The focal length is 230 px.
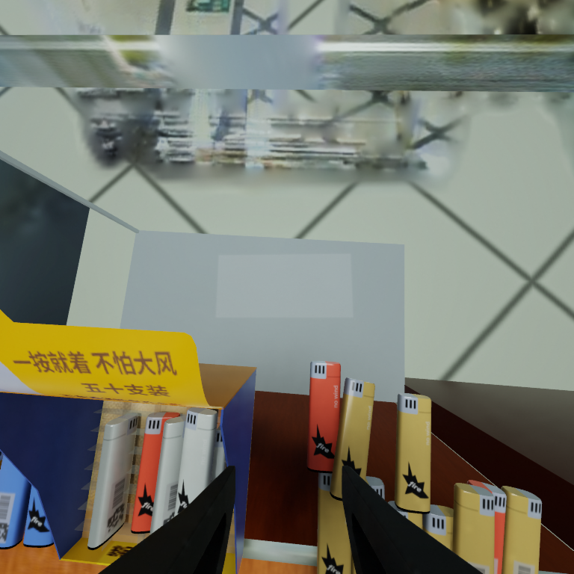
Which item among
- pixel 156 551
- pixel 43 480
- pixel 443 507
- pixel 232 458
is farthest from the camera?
pixel 443 507

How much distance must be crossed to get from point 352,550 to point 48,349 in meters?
0.13

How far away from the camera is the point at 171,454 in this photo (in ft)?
0.56

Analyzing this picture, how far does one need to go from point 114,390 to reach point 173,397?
22 mm

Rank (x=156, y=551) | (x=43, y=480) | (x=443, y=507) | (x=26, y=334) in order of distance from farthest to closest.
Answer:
(x=443, y=507)
(x=43, y=480)
(x=26, y=334)
(x=156, y=551)

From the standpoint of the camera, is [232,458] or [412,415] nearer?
[232,458]

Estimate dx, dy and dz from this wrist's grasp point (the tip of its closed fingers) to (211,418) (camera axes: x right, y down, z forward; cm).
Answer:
(-5.7, 1.5, 7.3)

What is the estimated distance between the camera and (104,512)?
164mm

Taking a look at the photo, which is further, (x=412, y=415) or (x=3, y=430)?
(x=412, y=415)

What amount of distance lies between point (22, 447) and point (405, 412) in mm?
255

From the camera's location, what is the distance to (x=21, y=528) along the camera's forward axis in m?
0.18

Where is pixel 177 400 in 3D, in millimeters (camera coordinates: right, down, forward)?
(-41, 43, 87)

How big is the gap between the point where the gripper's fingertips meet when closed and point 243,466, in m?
0.08

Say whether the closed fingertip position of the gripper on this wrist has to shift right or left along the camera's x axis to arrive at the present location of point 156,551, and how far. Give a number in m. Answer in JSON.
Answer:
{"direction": "left", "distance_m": 0.030}

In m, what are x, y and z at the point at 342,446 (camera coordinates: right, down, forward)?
(0.041, 0.118, 0.169)

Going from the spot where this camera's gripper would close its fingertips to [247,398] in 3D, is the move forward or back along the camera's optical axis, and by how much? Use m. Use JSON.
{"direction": "forward", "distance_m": 0.067}

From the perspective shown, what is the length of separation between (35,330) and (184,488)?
0.16 meters

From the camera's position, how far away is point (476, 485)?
0.568 feet

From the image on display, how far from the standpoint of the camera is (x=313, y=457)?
0.580 feet

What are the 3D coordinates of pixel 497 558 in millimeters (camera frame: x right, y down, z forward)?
(149, 192, 162)

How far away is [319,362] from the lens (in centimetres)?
19.1

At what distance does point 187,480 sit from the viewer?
166 mm

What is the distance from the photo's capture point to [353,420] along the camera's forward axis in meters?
0.17

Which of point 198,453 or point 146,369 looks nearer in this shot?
point 146,369

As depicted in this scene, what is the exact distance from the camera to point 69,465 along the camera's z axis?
169mm

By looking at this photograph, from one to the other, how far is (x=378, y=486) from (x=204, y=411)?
0.14m
